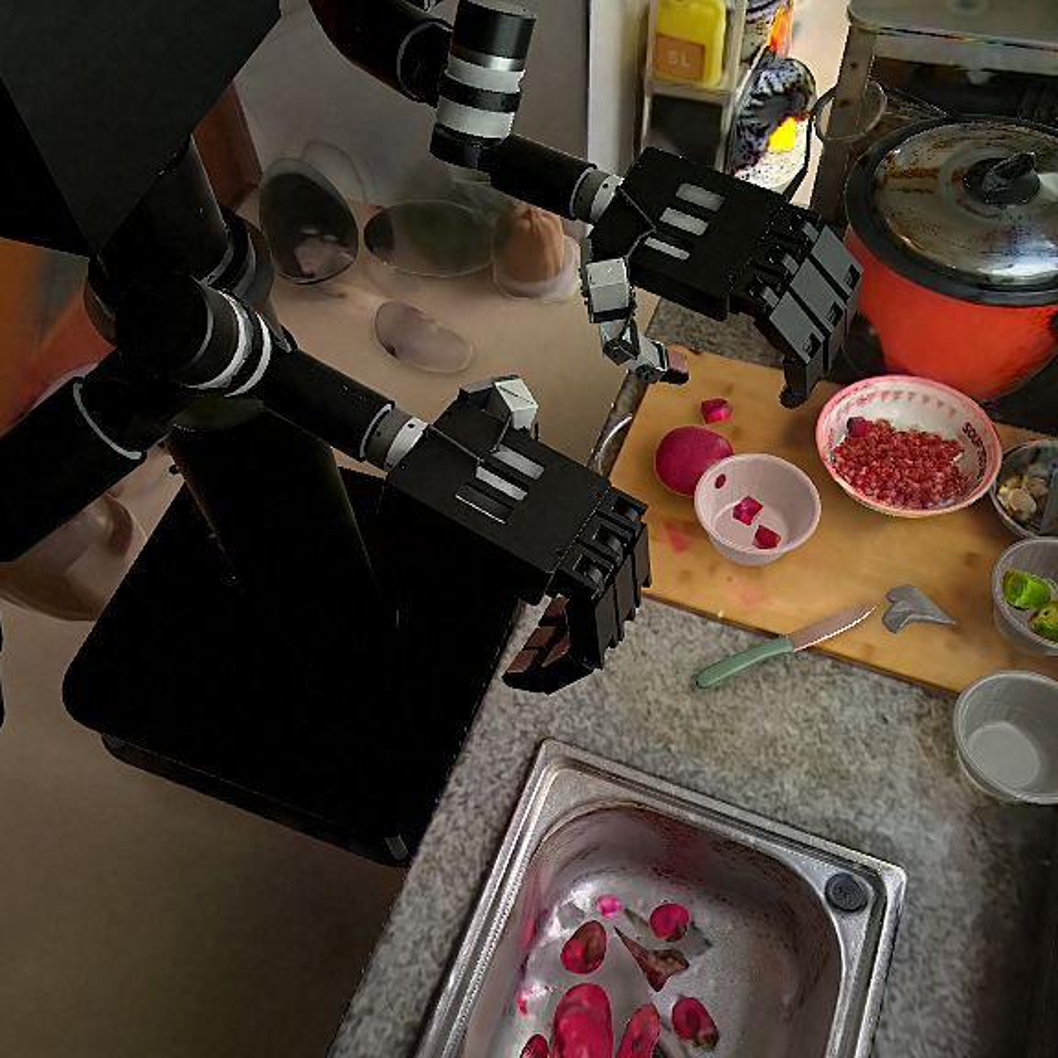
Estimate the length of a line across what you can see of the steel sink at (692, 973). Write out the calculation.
Physical size: about 35.1 cm
Endpoints: (480, 896), (873, 1040)
Size in the image = sqrt((873 - 480)^2 + (1040 - 896)^2) = 419 px
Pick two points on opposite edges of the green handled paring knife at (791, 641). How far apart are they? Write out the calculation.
Physical size: about 19.7 cm
Endpoints: (696, 682), (876, 606)
Size in the image = sqrt((876 - 696)^2 + (682 - 606)^2) = 195 px
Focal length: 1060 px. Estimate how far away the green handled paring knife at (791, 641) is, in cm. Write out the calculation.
Depth = focal length * physical size / size in the image = 1060 * 19.7 / 195 = 107.1 cm
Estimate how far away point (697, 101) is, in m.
2.341
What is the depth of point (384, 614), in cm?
154.1
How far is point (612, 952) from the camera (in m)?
1.099
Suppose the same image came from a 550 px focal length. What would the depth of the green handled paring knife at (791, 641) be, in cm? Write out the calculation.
Depth = focal length * physical size / size in the image = 550 * 19.7 / 195 = 55.6 cm
